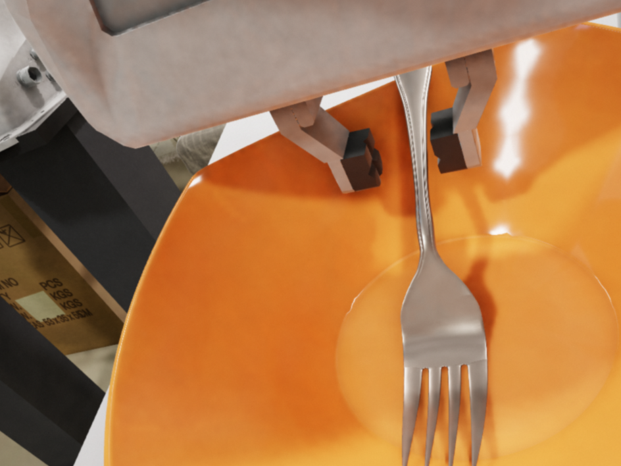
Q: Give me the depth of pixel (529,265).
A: 0.187 m.
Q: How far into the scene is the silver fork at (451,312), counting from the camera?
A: 0.176 m.
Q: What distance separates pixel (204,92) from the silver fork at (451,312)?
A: 0.109 m.
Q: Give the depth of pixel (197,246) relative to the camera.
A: 0.202 m.
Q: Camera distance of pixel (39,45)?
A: 0.168 m.
